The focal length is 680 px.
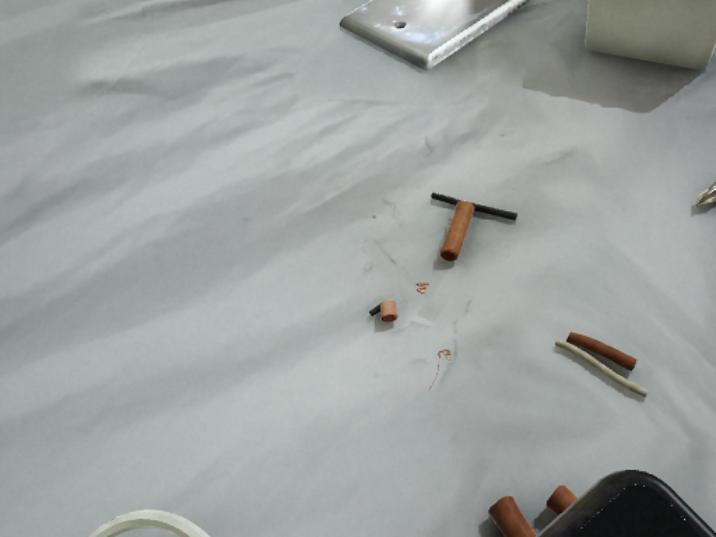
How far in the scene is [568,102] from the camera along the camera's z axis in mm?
317

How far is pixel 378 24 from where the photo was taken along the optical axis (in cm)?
37.1

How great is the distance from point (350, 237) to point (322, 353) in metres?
0.06

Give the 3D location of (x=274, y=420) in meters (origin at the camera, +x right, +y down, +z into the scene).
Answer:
(-0.029, 0.053, 0.236)

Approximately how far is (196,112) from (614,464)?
261 millimetres

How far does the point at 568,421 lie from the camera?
0.22 meters

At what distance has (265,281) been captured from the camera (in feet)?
0.90

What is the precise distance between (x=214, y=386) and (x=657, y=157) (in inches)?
8.07

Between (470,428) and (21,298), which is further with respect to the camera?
(21,298)

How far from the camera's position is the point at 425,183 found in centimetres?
29.7

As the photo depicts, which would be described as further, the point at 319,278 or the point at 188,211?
the point at 188,211

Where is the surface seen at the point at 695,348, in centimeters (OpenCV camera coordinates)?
(11.4, 2.7, 23.0)

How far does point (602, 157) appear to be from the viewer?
0.29m

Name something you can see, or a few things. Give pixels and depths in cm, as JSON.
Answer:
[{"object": "white offcut", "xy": [610, 372], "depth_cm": 22.5}, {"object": "brown offcut", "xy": [593, 347], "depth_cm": 23.1}, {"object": "reddish-brown offcut", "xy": [460, 218], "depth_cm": 27.1}]

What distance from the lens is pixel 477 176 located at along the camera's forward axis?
29.5 centimetres

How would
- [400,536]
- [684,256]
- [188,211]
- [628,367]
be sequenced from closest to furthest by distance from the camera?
[400,536] → [628,367] → [684,256] → [188,211]

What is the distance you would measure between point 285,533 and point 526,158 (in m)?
0.18

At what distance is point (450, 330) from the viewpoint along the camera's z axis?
0.814 feet
